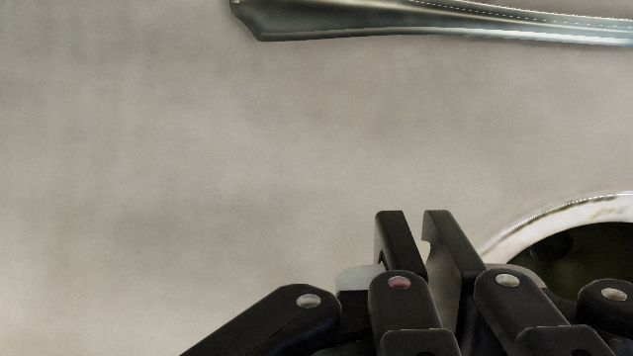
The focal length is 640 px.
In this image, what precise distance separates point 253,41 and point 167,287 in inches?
4.05

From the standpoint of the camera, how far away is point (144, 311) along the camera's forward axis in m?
0.244

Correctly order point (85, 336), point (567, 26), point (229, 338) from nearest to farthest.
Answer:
point (229, 338) < point (567, 26) < point (85, 336)

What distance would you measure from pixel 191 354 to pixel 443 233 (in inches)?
2.82

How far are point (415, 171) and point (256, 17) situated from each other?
75 millimetres

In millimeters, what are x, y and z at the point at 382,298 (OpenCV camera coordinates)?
(12, 22, 118)

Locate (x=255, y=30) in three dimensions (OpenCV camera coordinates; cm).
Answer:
(-1.7, -4.2, 17.9)

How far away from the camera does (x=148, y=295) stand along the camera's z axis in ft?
0.784

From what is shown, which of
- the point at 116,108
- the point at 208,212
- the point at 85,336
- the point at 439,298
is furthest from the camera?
the point at 85,336

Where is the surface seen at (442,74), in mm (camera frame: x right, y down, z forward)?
(38, -31, 194)

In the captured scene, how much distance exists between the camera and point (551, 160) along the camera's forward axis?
0.704 feet

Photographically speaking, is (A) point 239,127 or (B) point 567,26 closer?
(B) point 567,26

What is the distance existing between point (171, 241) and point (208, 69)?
0.068 m

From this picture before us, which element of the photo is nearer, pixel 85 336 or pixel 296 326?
pixel 296 326

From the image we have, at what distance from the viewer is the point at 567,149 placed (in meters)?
0.212

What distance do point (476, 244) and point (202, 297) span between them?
0.104 metres

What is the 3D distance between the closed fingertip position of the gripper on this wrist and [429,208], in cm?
5.6

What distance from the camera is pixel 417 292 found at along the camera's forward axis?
12.0 cm

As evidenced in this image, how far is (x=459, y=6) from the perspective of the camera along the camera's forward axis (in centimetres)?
17.4

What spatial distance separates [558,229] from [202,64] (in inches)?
5.61

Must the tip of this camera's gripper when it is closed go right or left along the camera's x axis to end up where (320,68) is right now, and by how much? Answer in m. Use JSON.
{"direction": "left", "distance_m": 0.023}

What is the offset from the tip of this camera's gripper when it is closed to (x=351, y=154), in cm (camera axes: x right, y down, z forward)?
(-1.3, -2.5, 3.9)

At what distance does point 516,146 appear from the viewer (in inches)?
8.30

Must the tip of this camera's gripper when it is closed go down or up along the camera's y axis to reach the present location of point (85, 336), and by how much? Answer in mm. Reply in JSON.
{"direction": "down", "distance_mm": 45}

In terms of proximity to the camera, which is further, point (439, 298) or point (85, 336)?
point (85, 336)

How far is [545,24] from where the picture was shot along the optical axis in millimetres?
174

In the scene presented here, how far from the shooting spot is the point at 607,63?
0.195m
